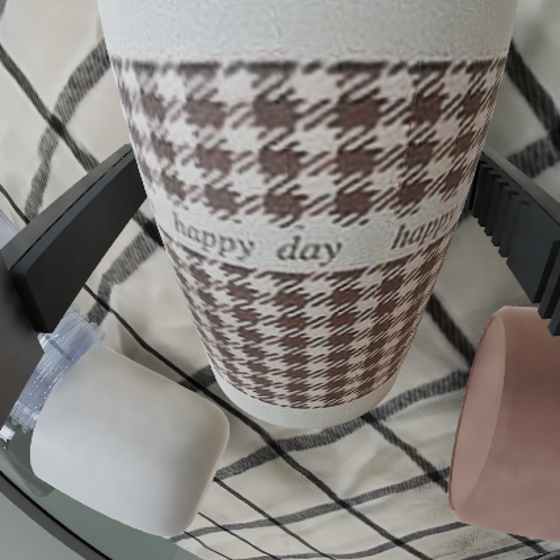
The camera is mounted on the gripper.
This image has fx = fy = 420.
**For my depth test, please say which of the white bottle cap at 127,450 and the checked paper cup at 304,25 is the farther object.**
white bottle cap

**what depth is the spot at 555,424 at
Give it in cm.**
6.8

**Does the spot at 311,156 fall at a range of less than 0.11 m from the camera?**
Yes.

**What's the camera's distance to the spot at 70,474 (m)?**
0.130

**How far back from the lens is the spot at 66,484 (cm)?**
13.3

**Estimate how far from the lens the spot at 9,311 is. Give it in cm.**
5.1

